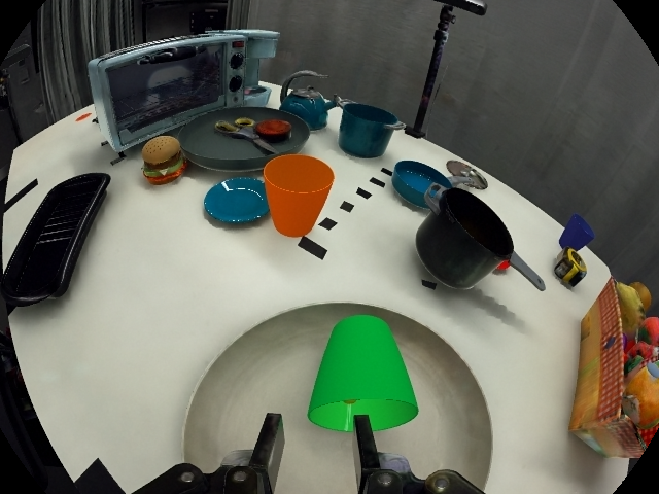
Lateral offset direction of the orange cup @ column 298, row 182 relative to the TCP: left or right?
left
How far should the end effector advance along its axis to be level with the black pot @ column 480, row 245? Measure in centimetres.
about 12.9 centimetres
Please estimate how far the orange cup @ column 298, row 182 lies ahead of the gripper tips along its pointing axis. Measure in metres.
about 0.222 metres
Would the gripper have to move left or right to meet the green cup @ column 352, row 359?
right
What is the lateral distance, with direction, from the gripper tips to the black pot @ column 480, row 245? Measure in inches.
right 6.2 inches
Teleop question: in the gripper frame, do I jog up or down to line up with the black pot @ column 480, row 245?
up
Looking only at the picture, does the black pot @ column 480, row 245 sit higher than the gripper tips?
yes
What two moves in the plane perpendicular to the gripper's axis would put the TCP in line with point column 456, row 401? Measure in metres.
right 0.127 metres, down 0.062 metres
